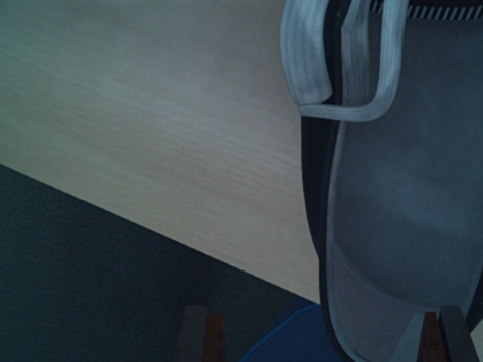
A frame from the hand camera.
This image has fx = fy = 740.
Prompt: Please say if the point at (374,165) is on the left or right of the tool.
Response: right

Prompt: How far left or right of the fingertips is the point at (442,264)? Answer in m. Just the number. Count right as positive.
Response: 0.040

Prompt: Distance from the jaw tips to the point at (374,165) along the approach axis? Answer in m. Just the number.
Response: 0.081

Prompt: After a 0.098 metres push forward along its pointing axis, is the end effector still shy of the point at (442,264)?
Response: no

